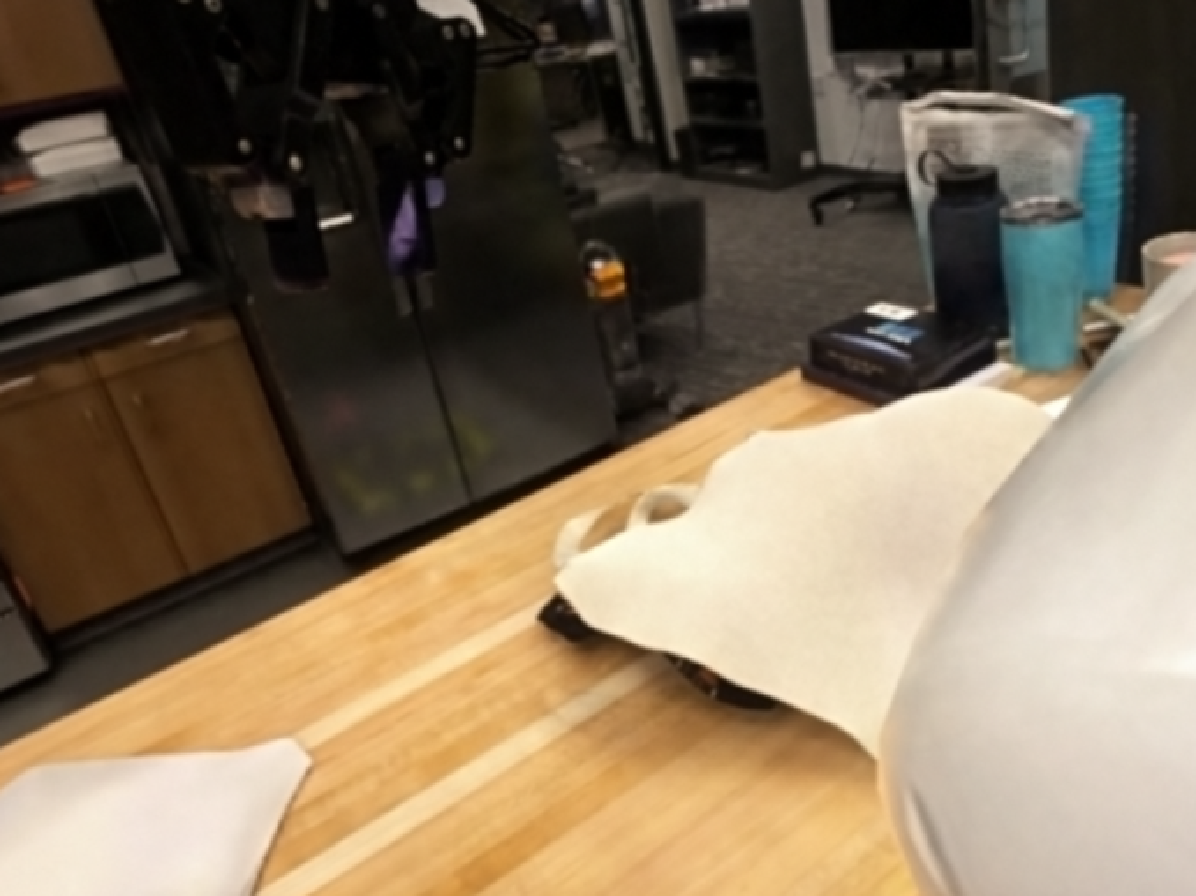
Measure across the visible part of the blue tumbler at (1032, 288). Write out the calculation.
Actual size ≈ 7.9 cm
Edges: (1005, 288), (1081, 288)
Apparent size = 1081 - 1005 = 76 px
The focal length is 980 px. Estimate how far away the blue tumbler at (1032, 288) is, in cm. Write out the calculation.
Distance from the camera = focal length × actual size / apparent size = 980 × 7.9 / 76 = 101.9 cm
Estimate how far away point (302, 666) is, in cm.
81.2
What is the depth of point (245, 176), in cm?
33.5
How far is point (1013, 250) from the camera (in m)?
1.049
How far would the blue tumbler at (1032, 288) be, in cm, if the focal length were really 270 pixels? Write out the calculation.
Distance from the camera = focal length × actual size / apparent size = 270 × 7.9 / 76 = 28.1 cm
